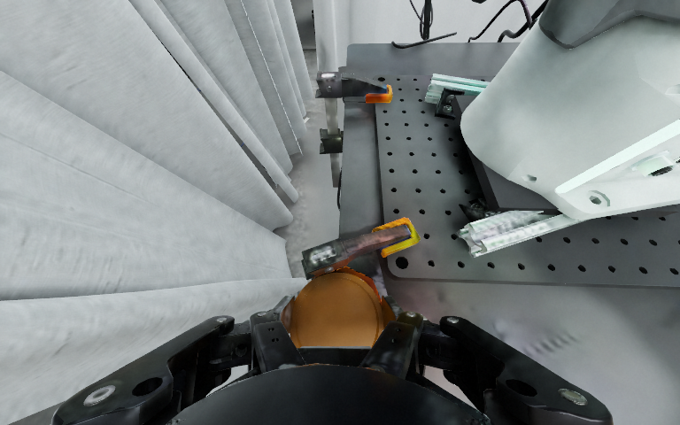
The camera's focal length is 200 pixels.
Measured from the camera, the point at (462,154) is 23.1 centimeters away.
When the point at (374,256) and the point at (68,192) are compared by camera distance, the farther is the point at (68,192).
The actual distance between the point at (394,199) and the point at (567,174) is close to 12.9 centimeters.
